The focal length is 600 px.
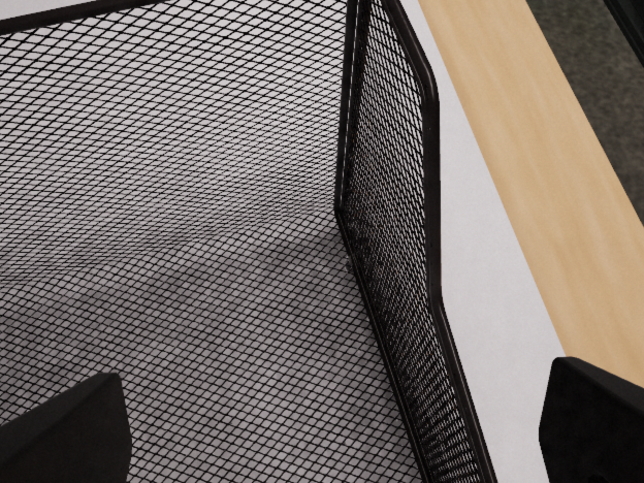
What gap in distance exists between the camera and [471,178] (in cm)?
31.7

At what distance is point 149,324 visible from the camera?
0.271 m

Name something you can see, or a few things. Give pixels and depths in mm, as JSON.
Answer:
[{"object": "black wire mesh basket", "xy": [418, 428], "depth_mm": 244}]

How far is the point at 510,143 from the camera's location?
13.78 inches

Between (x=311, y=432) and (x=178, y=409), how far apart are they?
58 millimetres

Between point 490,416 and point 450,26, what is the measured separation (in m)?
0.250

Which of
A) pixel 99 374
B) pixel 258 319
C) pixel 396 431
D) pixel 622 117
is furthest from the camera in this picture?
pixel 622 117

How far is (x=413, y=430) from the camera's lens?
0.816ft

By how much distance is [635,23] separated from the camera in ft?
3.869

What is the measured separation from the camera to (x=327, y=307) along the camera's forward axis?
28.6 cm

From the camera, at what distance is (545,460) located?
0.081 m

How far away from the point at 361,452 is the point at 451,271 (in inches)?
3.76

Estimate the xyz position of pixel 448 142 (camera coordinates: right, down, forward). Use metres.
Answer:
(0.068, -0.053, 0.326)

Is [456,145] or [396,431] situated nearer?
[396,431]

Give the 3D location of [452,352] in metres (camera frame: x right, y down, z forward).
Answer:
(0.038, 0.033, 0.177)

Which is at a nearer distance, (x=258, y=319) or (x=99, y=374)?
(x=99, y=374)

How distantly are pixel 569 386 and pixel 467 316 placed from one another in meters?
0.215

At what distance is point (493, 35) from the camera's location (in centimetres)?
38.6
